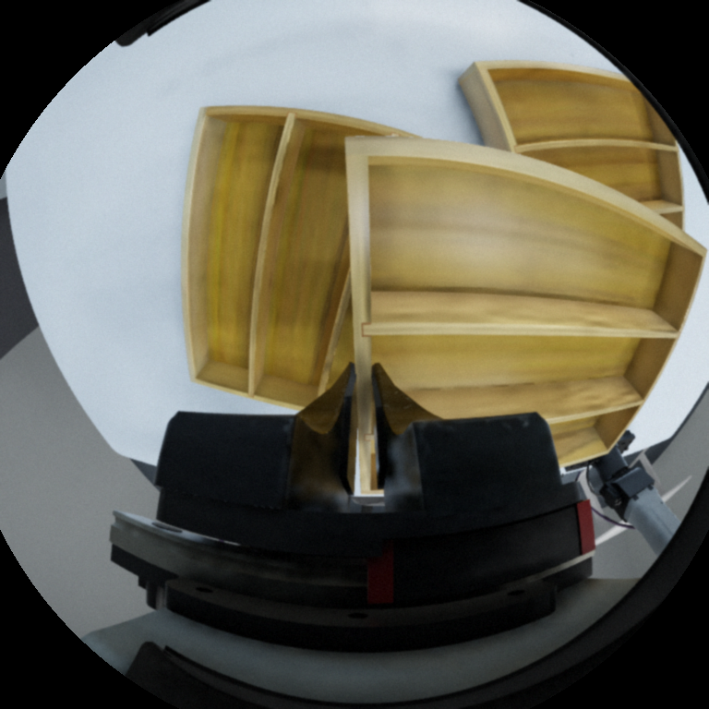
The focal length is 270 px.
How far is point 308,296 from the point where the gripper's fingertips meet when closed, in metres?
0.11

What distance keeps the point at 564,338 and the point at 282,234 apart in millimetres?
224

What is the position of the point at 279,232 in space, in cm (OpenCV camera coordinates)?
(-6.0, -9.7, 19.5)

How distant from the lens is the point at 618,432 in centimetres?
16.2

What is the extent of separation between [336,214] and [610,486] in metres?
0.59

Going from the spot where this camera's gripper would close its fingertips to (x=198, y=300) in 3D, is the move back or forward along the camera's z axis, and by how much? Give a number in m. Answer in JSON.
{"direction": "forward", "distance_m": 0.076}

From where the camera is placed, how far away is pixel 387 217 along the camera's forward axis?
0.11 m

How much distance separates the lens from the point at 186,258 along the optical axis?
0.582 ft

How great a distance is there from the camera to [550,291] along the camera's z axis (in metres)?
0.13

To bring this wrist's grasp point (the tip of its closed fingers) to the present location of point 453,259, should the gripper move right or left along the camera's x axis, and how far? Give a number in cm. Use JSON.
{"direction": "right", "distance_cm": 4.4}

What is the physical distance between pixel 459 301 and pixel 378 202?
0.06m

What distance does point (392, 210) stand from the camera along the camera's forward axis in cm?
11.0

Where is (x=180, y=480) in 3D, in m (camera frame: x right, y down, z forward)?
(-0.022, 0.016, 0.027)

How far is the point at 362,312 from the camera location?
10.3 centimetres

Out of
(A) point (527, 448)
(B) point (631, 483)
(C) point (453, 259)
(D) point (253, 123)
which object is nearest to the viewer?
(A) point (527, 448)

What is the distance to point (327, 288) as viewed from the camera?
0.745ft

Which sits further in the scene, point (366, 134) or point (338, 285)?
point (338, 285)

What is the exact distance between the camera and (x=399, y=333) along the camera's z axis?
10.8 centimetres

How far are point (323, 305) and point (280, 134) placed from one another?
15.1cm

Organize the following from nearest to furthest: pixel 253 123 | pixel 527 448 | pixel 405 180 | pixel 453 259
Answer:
pixel 527 448 < pixel 405 180 < pixel 453 259 < pixel 253 123

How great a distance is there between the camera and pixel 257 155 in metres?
0.16

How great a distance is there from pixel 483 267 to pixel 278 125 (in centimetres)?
18.0

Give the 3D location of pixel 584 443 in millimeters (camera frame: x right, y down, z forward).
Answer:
(223, 86, 187)

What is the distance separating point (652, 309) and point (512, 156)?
20.1cm

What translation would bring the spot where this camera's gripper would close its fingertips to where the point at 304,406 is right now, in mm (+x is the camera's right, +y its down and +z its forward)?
(-54, 47, 119)

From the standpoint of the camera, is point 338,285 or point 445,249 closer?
point 445,249
